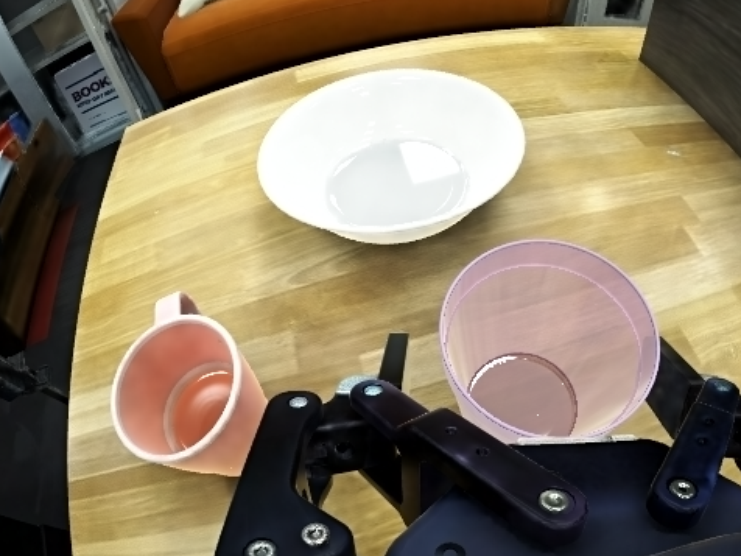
the pink mug camera depth	196 millimeters
the white bowl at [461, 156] depth estimate	290 millimeters
Euclidean distance to the purple cup from fingertips	45 millimeters
axial distance tip to the point at [690, 52]	237 millimeters
lateral correction for the pink mug	Left: 145 millimeters
the white bowl side relative to gripper (left/right)	Left
horizontal and vertical TCP correction for the point at [690, 52]	Right: 196 millimeters, up: 181 millimeters
